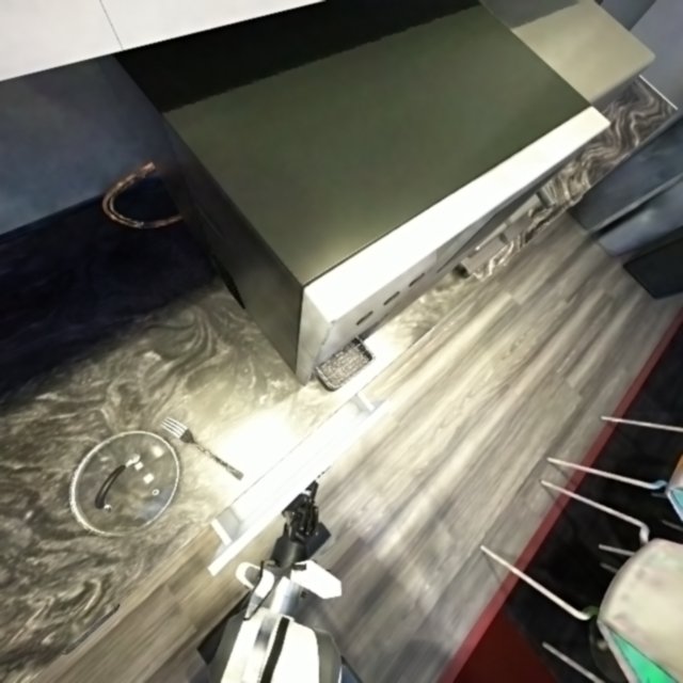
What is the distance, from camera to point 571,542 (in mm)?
1463

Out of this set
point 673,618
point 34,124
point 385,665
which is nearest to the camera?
point 34,124

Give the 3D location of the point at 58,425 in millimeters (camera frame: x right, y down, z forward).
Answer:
(-512, 151, 477)

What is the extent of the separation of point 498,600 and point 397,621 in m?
0.535

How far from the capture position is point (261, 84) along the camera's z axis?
0.232m

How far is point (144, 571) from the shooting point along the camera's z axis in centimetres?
44.5

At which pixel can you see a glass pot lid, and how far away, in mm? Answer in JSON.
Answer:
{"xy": [138, 492], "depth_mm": 449}

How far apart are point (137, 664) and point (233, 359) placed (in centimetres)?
142.7

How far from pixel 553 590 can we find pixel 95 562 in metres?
2.013

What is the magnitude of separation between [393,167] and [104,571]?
71.8 cm

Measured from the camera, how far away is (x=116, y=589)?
1.419 feet

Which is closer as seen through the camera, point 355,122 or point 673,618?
point 355,122

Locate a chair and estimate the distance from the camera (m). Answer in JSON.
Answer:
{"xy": [674, 496], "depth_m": 1.136}

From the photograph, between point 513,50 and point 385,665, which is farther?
point 385,665

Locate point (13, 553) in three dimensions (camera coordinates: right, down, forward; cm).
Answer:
(-52.5, 33.9, 42.2)

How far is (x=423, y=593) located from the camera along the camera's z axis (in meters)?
1.268

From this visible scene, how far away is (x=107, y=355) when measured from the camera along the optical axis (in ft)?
1.711

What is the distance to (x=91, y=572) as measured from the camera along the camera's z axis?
43.3 cm

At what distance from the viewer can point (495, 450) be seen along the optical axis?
5.002 feet
